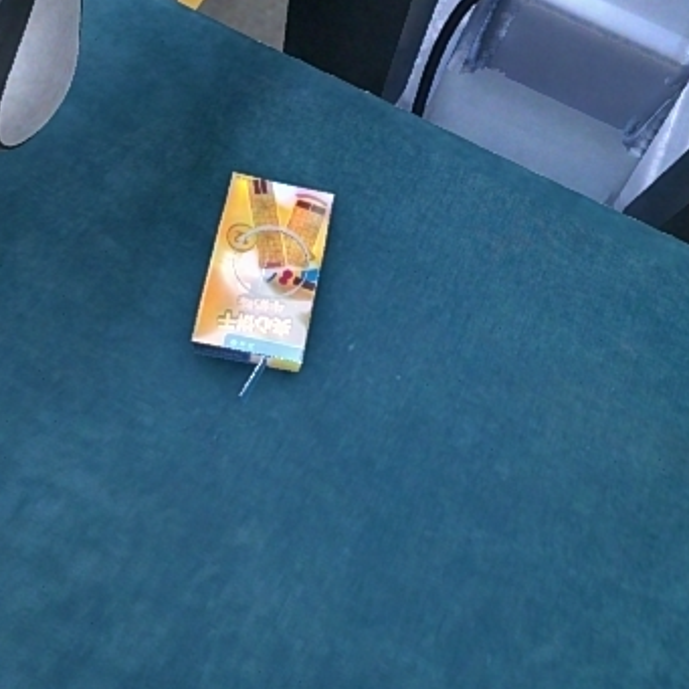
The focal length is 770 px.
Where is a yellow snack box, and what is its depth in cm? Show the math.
Pixel: (243, 334)
Edge pixels: (244, 361), (283, 184)
Span in pixels = √((283 - 244)² + (361 - 184)²) = 181 px
Physical span ≈ 15.1 cm
Depth = focal length · physical span / span in pixels = 770 · 15.1 / 181 = 64.2 cm
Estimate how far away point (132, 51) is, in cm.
69.6
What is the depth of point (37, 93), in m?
0.34
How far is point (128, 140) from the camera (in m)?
0.67
